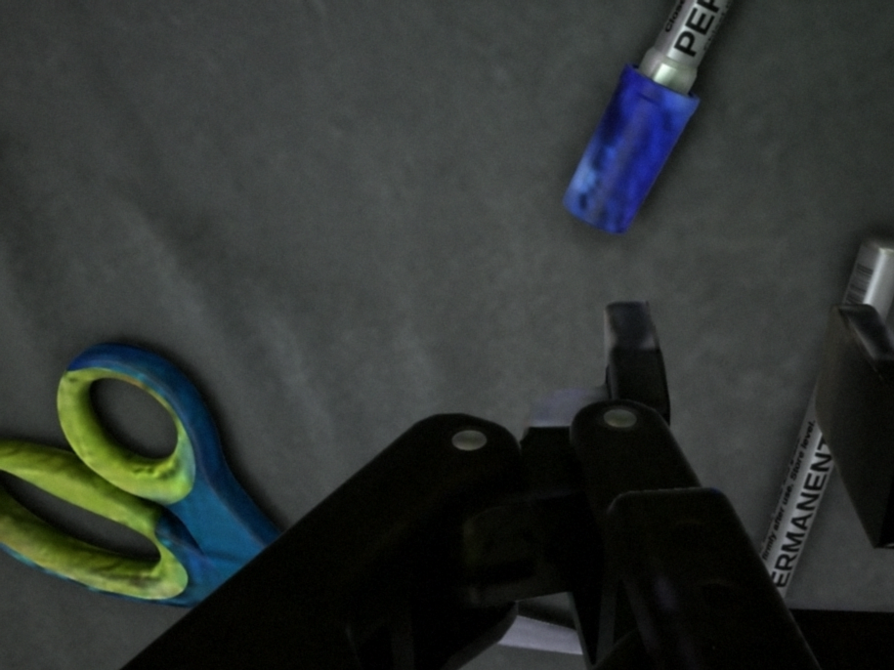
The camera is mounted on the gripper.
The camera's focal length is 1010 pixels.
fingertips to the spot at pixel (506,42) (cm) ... 11.1
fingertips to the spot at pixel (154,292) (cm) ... 18.0
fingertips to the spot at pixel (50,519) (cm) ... 24.8
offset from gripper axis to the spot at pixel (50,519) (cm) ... 19.1 left and 11.7 down
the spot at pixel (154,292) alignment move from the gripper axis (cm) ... 14.2 left and 3.5 down
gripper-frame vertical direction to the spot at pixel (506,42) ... up
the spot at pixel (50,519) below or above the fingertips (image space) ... below
